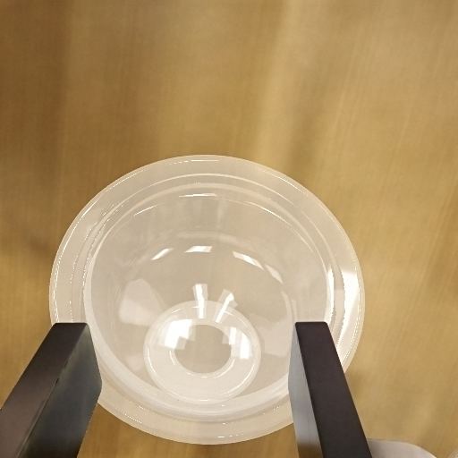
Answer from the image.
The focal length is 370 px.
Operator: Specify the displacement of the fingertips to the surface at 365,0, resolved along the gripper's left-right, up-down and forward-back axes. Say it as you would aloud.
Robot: Right by forty-four millimetres; up by seventy-six millimetres; forward by forty-eight millimetres
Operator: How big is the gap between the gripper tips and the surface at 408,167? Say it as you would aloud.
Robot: Eighty millimetres
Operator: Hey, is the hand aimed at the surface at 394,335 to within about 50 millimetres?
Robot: No
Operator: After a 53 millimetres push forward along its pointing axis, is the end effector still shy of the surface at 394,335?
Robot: No
